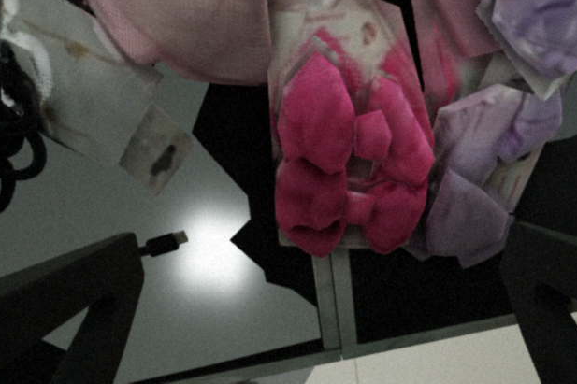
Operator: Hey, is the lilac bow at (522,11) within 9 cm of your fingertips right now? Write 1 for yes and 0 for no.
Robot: 0
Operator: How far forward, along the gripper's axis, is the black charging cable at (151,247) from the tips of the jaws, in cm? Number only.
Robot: 8.7
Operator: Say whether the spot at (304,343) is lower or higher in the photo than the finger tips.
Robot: lower
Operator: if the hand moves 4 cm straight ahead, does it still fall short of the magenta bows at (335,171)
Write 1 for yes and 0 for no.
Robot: 1
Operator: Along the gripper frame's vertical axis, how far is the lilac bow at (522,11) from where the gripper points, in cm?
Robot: up 4.6
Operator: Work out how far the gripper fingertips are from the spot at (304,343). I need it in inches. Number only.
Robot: 6.7
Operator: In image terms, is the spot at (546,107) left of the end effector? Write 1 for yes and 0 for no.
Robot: 0
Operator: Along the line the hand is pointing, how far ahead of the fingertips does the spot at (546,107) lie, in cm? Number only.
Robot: 10.3
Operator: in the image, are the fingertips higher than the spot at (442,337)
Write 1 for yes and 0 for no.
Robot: 1
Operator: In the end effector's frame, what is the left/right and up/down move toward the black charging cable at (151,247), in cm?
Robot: left 8.0 and down 6.2
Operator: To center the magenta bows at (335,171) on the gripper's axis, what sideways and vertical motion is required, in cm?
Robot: right 0.9 and down 1.7
